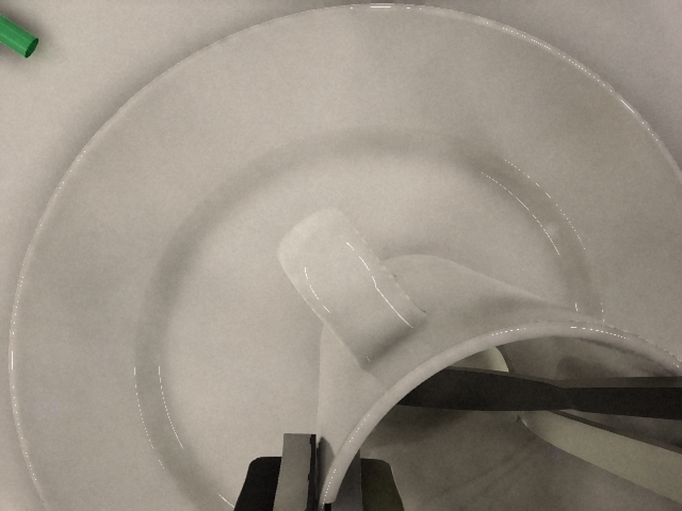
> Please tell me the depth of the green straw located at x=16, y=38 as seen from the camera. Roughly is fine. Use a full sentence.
The range from the camera to the green straw located at x=16, y=38 is 0.24 m.
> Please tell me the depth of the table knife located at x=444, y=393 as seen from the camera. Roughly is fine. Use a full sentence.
The range from the camera to the table knife located at x=444, y=393 is 0.19 m.
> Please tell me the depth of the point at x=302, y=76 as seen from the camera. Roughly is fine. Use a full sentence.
The range from the camera to the point at x=302, y=76 is 0.23 m.
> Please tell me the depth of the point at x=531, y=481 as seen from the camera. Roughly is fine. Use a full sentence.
The range from the camera to the point at x=531, y=481 is 0.20 m.
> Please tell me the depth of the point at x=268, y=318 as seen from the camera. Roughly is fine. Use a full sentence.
The range from the camera to the point at x=268, y=318 is 0.26 m.
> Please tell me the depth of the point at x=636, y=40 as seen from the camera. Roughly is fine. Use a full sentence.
The range from the camera to the point at x=636, y=40 is 0.27 m.
